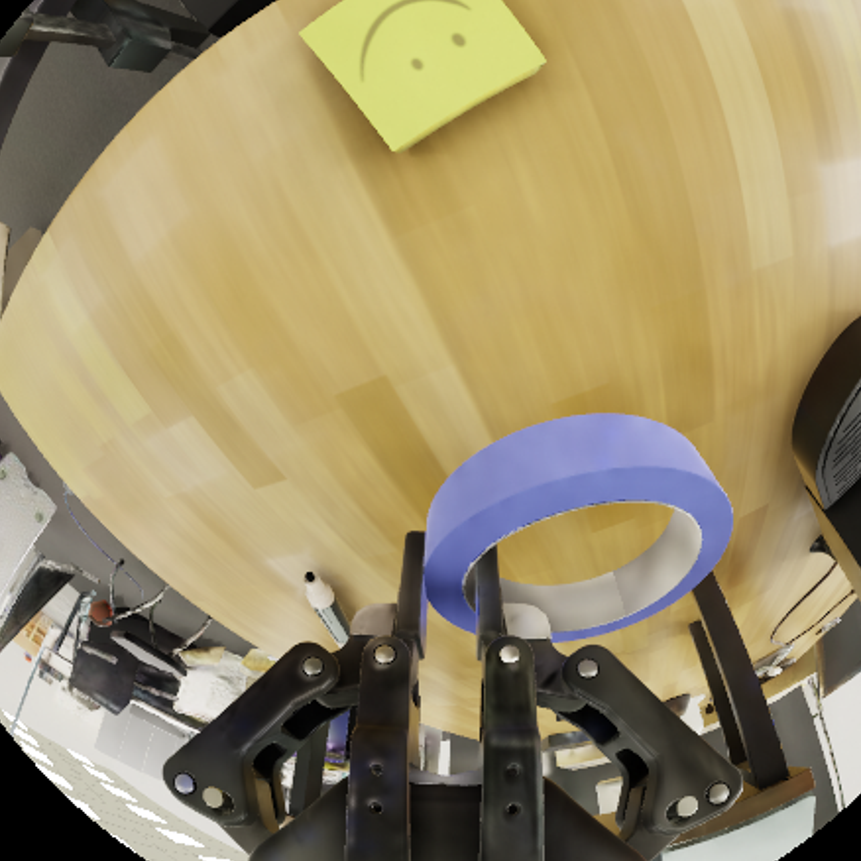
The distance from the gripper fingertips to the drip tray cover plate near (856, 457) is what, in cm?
24.0

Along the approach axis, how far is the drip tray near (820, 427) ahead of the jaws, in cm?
3.5

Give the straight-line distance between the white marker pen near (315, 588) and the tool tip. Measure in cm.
15.1

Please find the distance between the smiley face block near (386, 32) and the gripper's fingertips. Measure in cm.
16.0

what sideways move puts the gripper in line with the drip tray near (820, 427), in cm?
right: 19.1

